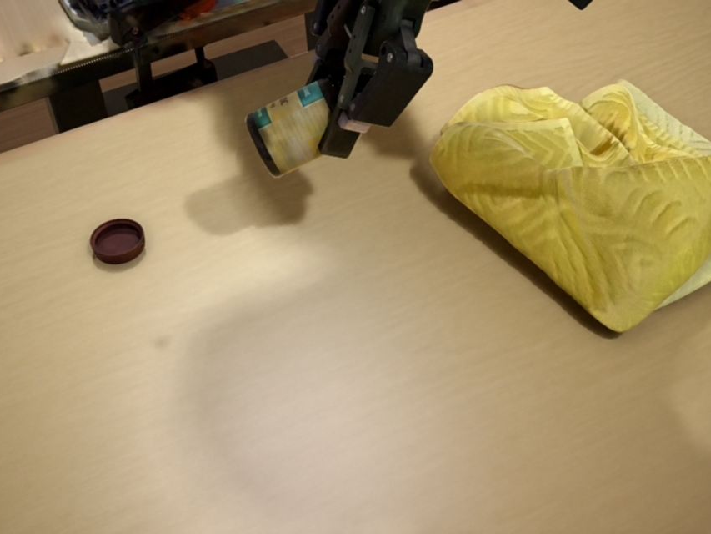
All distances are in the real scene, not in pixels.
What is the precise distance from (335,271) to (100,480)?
0.232 meters

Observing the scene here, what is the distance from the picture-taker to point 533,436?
70.8 cm

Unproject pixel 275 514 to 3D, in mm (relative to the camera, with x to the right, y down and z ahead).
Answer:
(-49, 152, 677)

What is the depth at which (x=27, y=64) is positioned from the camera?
1027mm

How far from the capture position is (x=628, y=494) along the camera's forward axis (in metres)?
0.675

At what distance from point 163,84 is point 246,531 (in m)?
0.544

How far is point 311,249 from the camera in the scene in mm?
839

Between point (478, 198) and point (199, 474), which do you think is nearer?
point (199, 474)

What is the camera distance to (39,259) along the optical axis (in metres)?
0.846

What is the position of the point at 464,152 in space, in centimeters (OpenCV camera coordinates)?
(8.1, -8.5, 82.1)

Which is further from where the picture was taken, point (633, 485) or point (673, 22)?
point (673, 22)

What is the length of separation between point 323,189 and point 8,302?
25.8 centimetres

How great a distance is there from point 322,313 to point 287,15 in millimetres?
417

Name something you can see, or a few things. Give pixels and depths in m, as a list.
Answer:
- yellow cloth (548,160): 0.834 m
- dark red bottle cap (113,249): 0.847 m

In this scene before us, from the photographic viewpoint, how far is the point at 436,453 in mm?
703

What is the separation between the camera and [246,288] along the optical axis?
813mm

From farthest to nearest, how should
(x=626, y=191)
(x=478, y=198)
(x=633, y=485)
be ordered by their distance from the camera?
(x=478, y=198) > (x=626, y=191) > (x=633, y=485)

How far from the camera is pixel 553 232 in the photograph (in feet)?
2.523
